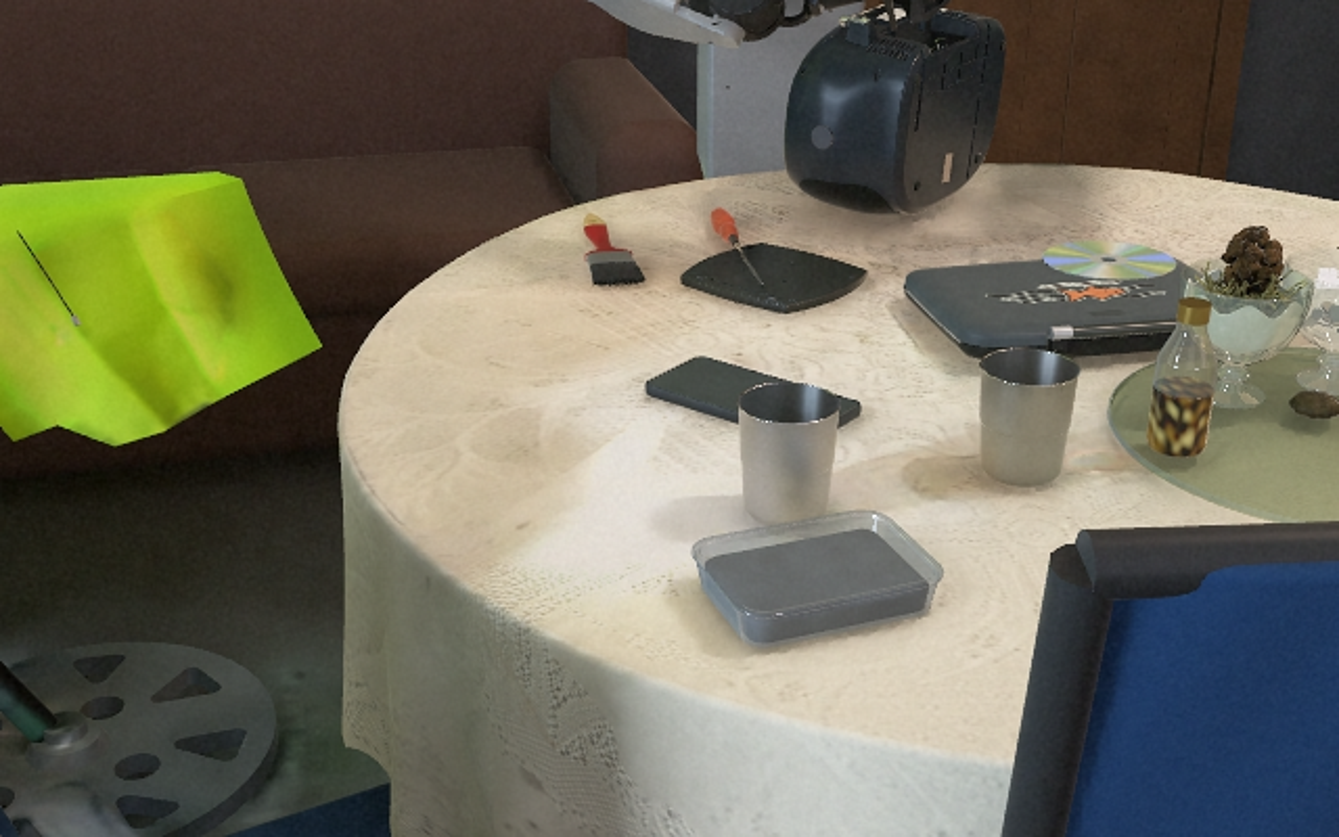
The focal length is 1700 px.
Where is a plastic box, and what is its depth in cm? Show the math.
Location: (768, 582)
Opposite edges: (709, 598), (928, 554)
Apparent size = √((928 - 709)² + (598 - 554)²) = 223 px
True size ≈ 14.1 cm
Distance = focal length × true size / apparent size = 1700 × 14.1 / 223 = 107.5 cm
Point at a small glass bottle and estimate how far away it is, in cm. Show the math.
Location: (1185, 381)
Opposite edges: (1175, 455), (1195, 297)
Apparent size = √((1195 - 1175)² + (455 - 297)²) = 159 px
True size ≈ 11.6 cm
Distance = focal length × true size / apparent size = 1700 × 11.6 / 159 = 124.0 cm
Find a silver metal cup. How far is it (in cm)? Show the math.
Location: (1015, 438)
Opposite edges: (1029, 349), (1029, 487)
Apparent size = 487 - 349 = 138 px
True size ≈ 10.2 cm
Distance = focal length × true size / apparent size = 1700 × 10.2 / 138 = 125.7 cm
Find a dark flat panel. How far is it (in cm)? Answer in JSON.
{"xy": [779, 293], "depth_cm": 154.7}
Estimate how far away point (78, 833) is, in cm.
211.6
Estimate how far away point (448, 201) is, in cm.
315.3
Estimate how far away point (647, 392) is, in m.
1.36
